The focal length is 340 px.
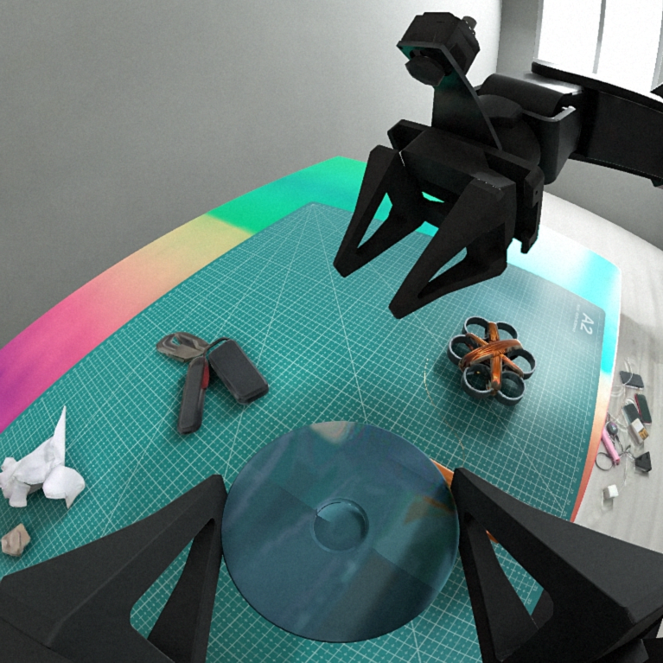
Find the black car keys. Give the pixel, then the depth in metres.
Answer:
[228, 353], 0.280 metres

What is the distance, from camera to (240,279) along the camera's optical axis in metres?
0.369

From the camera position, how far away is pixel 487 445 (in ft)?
0.740

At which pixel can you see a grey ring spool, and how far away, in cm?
(497, 353), 25.7 cm

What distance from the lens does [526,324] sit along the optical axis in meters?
0.308

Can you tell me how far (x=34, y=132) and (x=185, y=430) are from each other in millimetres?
646

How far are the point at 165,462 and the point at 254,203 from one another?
421mm

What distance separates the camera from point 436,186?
8.51 inches

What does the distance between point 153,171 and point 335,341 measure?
0.659m

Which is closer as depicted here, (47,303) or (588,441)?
(588,441)

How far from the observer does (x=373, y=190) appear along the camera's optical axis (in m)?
0.179

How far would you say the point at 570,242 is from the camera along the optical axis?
17.30 inches

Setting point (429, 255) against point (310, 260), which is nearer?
point (429, 255)

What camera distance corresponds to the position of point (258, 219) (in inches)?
18.68

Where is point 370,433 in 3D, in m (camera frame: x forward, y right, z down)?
(0.113, 0.013, 0.035)

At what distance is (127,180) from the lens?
1.992 ft

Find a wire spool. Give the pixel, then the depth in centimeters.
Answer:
[360, 562], 8.3 centimeters

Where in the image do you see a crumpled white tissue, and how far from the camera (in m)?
[44,474], 0.175 m

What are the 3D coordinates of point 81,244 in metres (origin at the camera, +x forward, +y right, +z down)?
(0.584, -0.543, -0.190)

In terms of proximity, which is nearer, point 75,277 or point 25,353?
point 25,353

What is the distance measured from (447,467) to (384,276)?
215mm
